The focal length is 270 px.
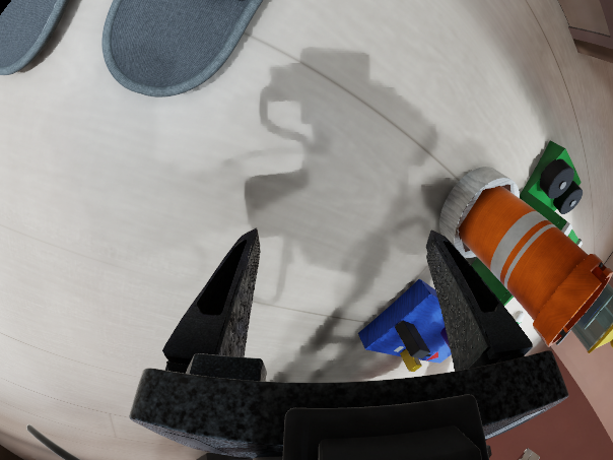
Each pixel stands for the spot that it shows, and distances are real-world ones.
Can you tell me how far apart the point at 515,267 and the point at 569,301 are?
2.22 inches

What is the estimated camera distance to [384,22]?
14.1cm

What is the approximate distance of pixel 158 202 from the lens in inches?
6.92

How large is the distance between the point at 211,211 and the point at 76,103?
0.128 meters

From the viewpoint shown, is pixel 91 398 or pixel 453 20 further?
pixel 91 398

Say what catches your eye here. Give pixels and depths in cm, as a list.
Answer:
- blue rectangular board (410,314): 28.5 cm
- orange tube (535,282): 15.0 cm

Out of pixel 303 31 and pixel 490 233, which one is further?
pixel 490 233

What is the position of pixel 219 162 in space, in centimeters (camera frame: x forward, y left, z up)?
(17.3, 5.8, 4.5)

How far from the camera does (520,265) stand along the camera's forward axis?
0.542 ft

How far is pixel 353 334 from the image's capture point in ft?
1.082

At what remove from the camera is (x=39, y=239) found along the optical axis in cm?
15.5

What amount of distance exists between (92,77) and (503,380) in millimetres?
234

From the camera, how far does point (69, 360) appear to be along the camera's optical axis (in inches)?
9.35

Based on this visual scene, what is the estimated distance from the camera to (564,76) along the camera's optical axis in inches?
7.07

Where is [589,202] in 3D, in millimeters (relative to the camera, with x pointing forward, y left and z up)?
(339, -566, 73)

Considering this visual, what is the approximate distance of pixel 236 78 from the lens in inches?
5.75

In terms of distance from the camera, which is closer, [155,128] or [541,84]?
[155,128]

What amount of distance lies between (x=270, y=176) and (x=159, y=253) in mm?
108
